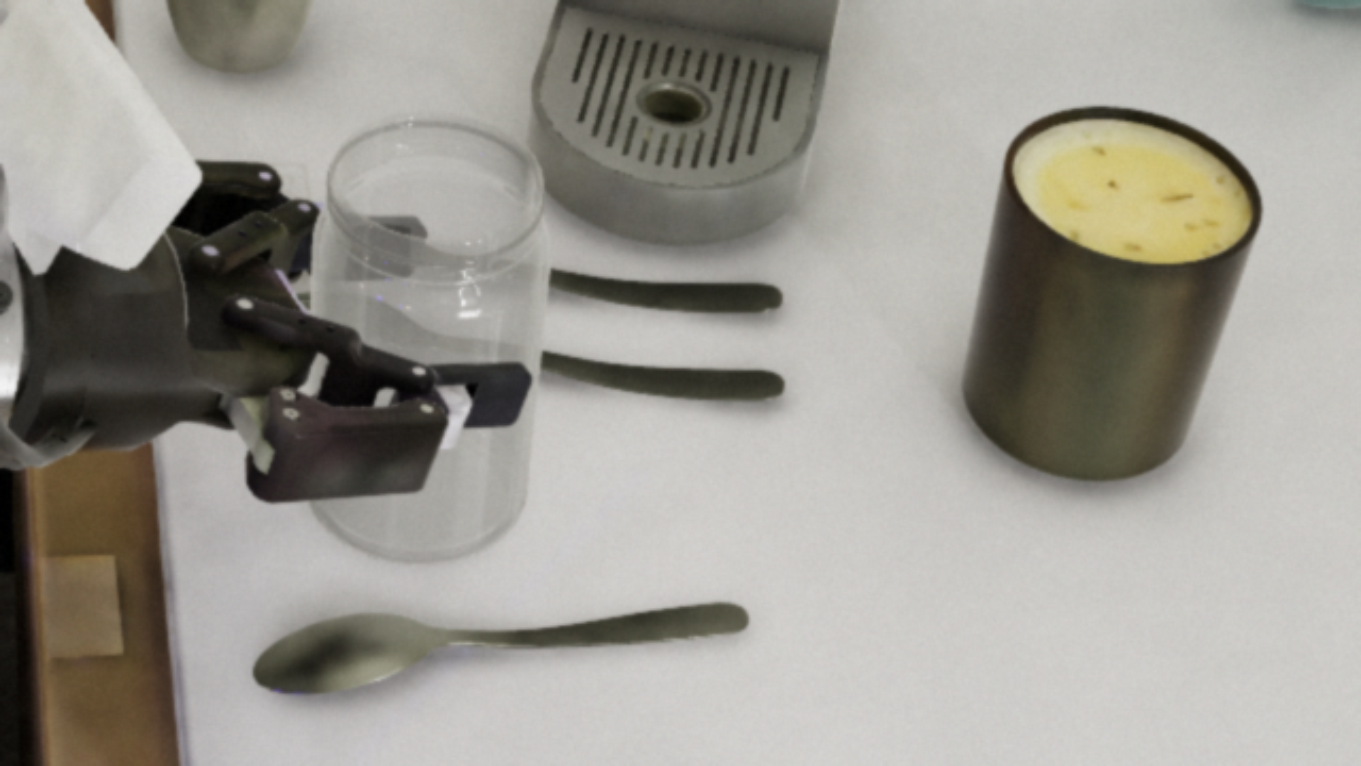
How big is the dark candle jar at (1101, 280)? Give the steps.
True span ≈ 13.0 cm
Endpoints: (1039, 469), (1157, 114)
Apparent span = √((1157 − 1039)² + (469 − 114)²) = 374 px
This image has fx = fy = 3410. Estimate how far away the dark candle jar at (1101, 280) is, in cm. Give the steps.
Depth = focal length × true span / apparent span = 3410 × 13.0 / 374 = 118.5 cm
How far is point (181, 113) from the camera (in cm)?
128.5
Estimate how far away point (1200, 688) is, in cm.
112.3
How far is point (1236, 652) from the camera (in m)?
1.138
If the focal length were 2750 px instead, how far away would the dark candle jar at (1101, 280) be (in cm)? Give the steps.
Depth = focal length × true span / apparent span = 2750 × 13.0 / 374 = 95.6 cm
